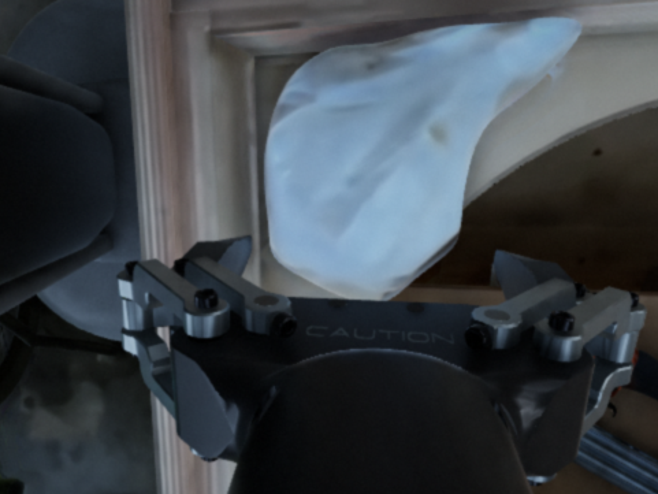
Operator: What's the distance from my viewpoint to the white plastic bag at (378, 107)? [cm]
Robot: 22.9 centimetres
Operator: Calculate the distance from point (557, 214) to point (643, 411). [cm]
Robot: 22.6 centimetres
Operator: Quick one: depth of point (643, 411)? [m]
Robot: 0.564 metres
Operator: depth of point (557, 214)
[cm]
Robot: 62.8 centimetres
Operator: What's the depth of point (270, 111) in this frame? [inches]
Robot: 12.0 inches
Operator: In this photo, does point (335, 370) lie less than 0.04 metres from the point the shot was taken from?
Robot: nope
